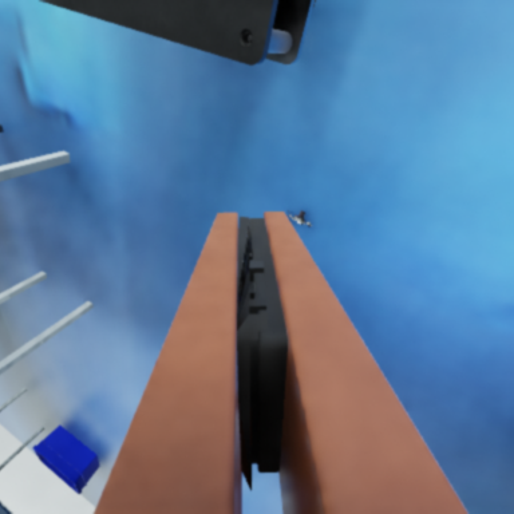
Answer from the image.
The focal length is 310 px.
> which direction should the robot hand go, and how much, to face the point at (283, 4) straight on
right: 0.044 metres, up: 0.116 metres
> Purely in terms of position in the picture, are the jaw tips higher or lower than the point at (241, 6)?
lower
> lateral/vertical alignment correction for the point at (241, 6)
left: 0.000 metres, up: 0.099 metres
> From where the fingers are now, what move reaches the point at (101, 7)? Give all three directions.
left: 0.146 metres, up: 0.113 metres, forward: 0.348 metres
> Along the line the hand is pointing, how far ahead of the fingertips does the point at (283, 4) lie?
about 0.347 metres
